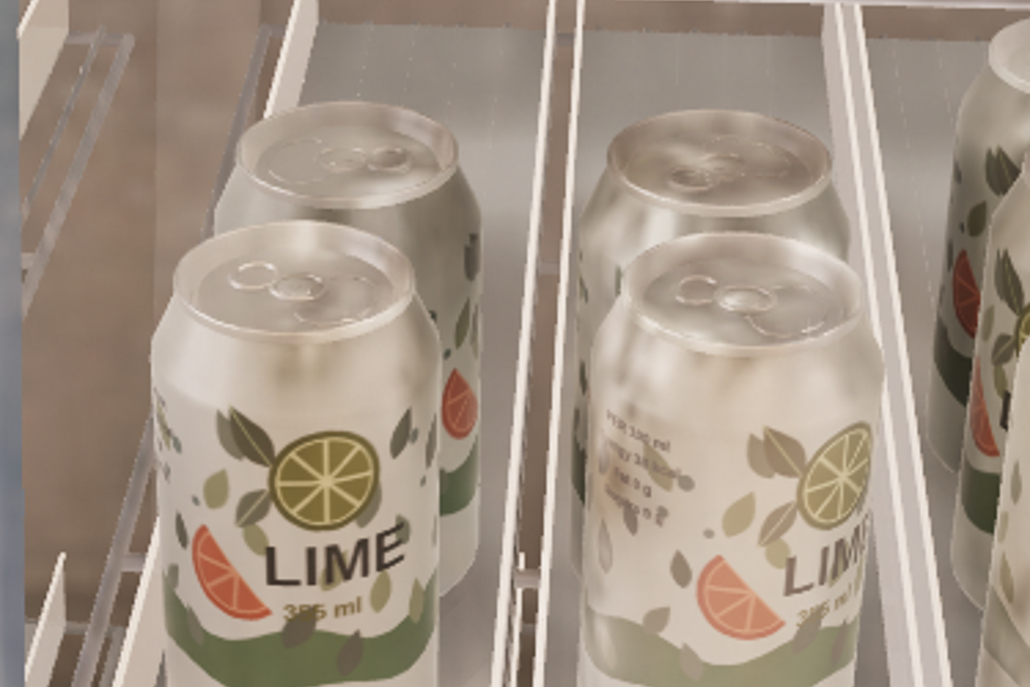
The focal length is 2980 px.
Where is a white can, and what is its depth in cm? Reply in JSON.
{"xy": [778, 504], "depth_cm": 65.5}
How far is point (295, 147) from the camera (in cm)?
73.1
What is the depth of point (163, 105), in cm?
117.5
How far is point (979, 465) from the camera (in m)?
0.744
